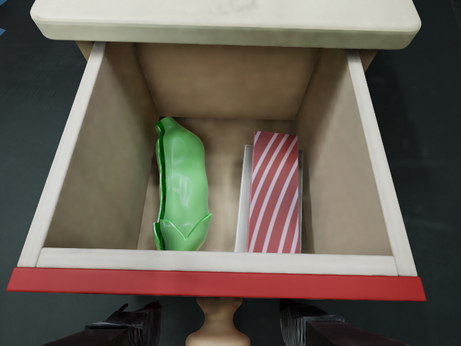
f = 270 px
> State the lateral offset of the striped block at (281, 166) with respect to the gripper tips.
right 3.2cm
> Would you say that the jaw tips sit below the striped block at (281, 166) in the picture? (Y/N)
Y
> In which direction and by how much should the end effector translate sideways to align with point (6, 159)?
left 16.2cm
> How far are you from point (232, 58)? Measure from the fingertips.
12.7cm
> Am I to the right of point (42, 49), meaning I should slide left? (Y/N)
Y
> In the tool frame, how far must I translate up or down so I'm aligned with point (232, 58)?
up 11.6cm
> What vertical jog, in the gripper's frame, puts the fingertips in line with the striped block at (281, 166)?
up 5.6cm
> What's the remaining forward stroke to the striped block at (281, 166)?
4.0cm
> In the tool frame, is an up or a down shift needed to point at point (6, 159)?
up
